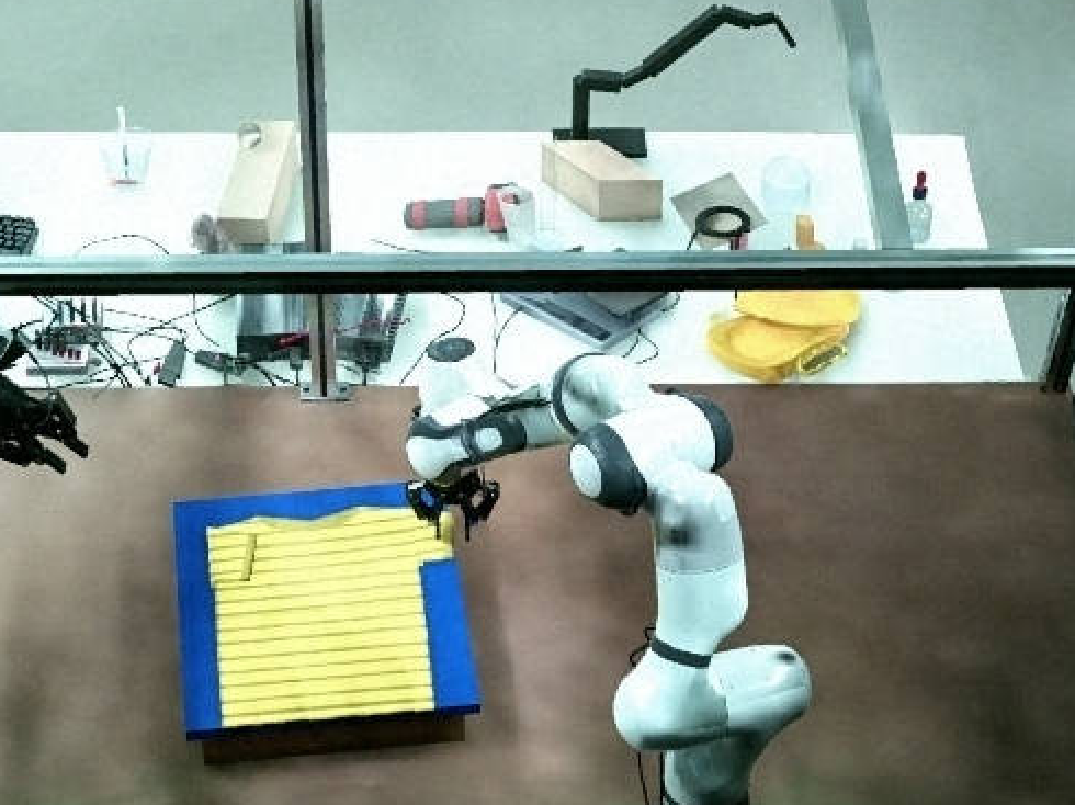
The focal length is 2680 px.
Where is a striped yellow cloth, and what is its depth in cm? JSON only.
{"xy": [347, 577], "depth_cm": 390.6}
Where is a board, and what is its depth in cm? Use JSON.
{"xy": [437, 604], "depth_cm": 387.3}
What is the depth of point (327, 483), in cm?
420.4
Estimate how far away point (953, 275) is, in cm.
269.8
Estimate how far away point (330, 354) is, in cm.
428.0
